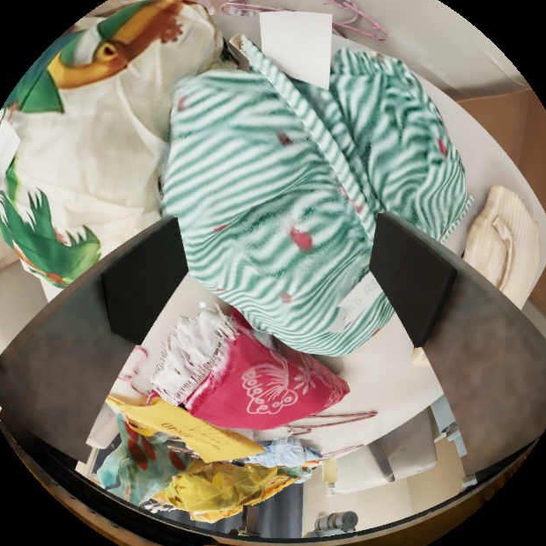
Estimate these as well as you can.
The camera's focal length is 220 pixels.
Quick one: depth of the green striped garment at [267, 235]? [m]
approximately 0.121 meters

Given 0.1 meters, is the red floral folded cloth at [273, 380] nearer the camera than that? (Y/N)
N

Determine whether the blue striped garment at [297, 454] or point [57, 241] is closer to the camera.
point [57, 241]

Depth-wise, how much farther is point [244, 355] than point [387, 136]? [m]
approximately 0.099 meters

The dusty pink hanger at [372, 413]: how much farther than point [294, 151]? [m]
approximately 0.278 meters

